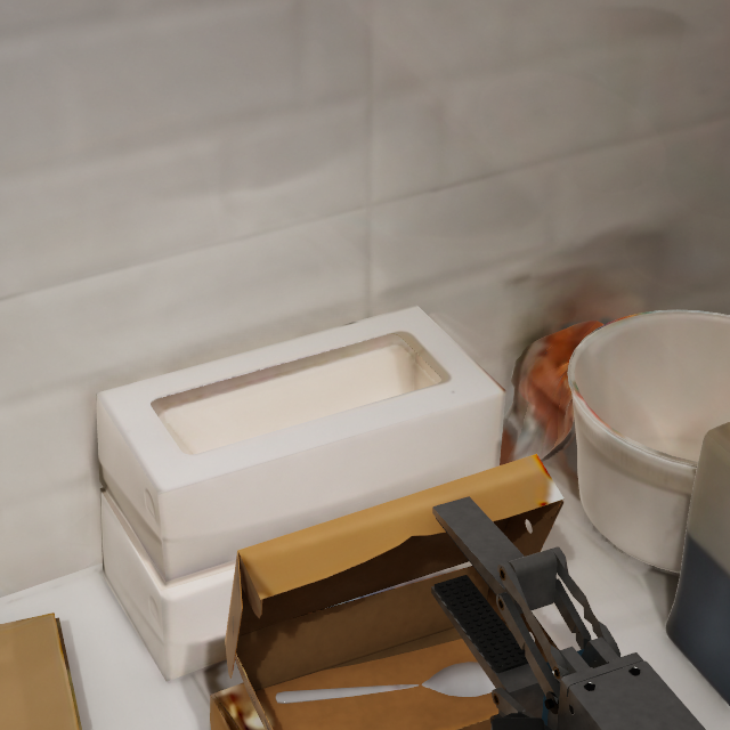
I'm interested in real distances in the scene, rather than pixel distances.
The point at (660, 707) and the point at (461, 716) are 28.0 cm apart.
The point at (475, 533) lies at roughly 74.0 cm from the camera.
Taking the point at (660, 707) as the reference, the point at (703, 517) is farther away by 30.8 cm.
